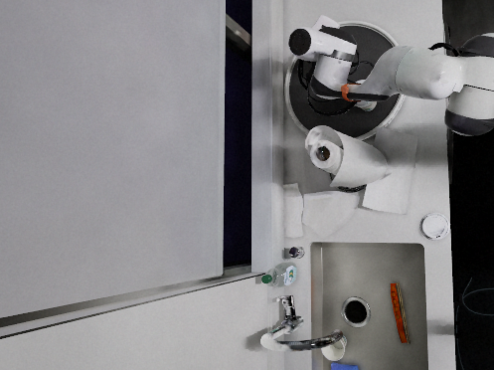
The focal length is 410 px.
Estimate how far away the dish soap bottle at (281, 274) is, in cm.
136.1
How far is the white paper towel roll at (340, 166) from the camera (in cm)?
128.5
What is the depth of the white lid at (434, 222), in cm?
132.9
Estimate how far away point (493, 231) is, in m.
2.06
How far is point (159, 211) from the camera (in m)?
1.05
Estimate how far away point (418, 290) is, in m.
1.53
